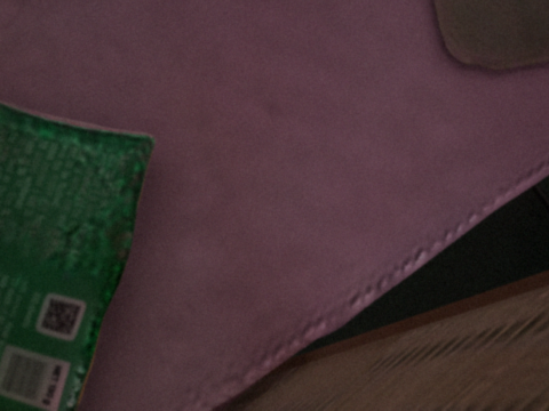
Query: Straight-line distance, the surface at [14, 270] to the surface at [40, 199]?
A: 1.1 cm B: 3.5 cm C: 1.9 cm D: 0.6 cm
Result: B
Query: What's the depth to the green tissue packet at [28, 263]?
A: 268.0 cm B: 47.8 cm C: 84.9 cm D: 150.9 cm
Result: B
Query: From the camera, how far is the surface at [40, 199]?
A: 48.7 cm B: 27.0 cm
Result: A
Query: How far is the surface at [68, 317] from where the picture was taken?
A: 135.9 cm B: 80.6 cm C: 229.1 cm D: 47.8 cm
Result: D
